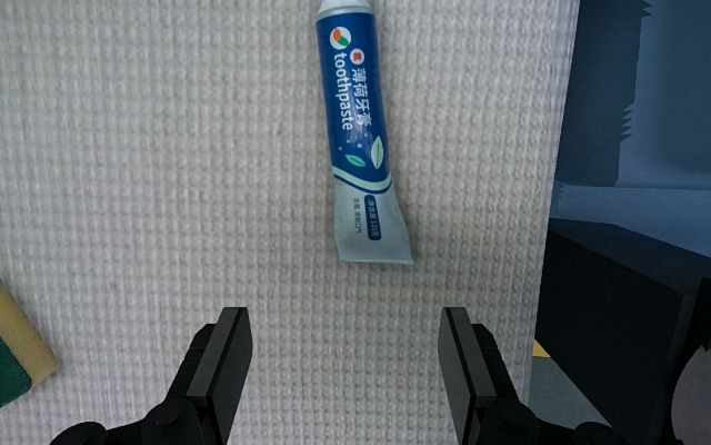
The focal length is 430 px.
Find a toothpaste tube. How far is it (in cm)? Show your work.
Pixel: (352, 111)
Edge pixels: (327, 138), (387, 129)
Size in the image = sqrt((387 - 327)^2 + (138 - 129)^2) = 61 px
True size ≈ 3.7 cm
Depth = focal length * true size / size in the image = 430 * 3.7 / 61 = 26.1 cm
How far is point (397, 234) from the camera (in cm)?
28.2
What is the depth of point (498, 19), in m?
0.274
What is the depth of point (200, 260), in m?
0.309
